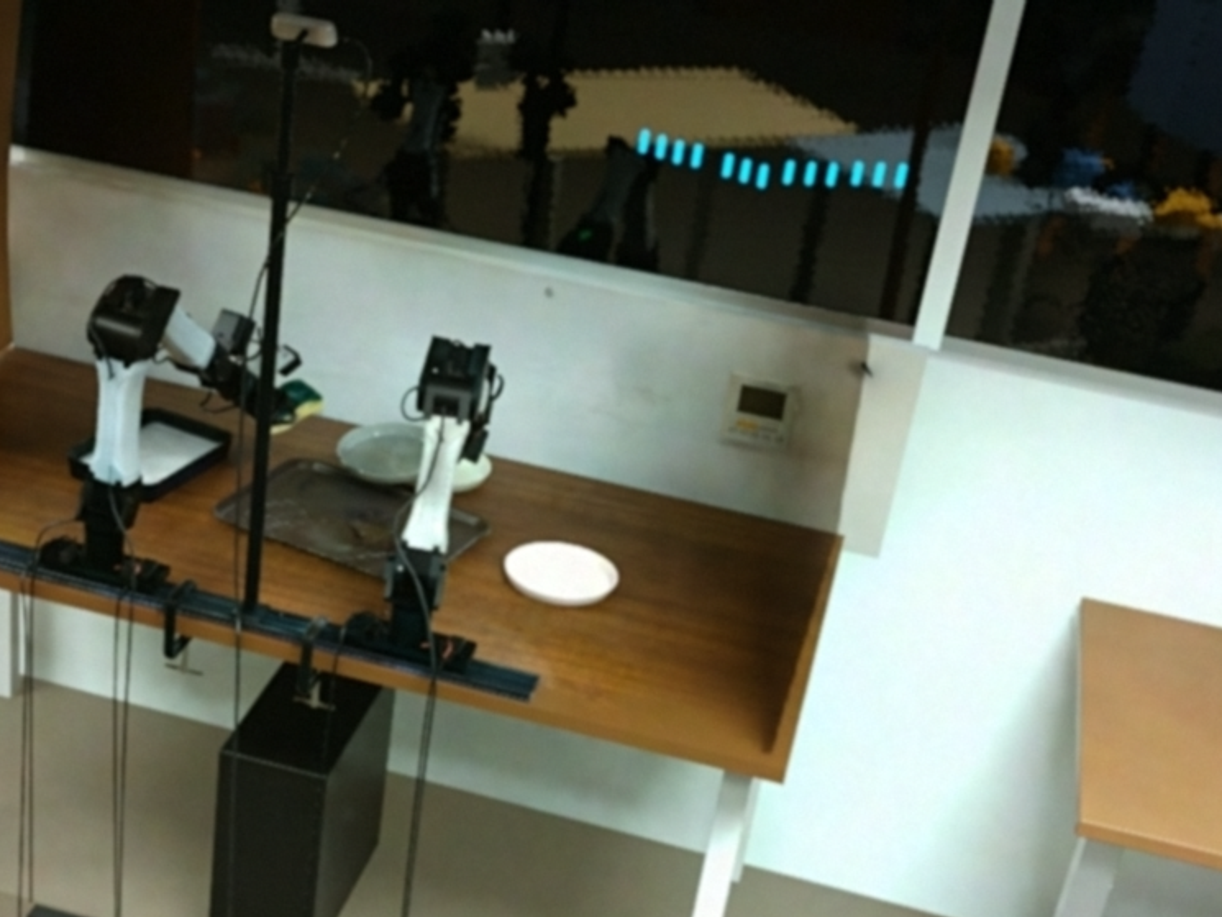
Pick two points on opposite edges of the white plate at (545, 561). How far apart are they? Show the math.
Real span ≈ 17.8 cm
Opposite edges: (508, 574), (616, 574)
Span in pixels = 616 − 508 = 108 px
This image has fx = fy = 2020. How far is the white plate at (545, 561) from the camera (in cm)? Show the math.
Distance from the camera = focal length × real span ÷ span in pixels = 2020 × 17.8 ÷ 108 = 332.9 cm
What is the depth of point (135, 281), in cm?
299.4
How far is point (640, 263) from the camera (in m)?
3.505
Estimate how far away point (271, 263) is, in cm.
277.7
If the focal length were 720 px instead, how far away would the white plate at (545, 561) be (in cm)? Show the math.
Distance from the camera = focal length × real span ÷ span in pixels = 720 × 17.8 ÷ 108 = 118.7 cm
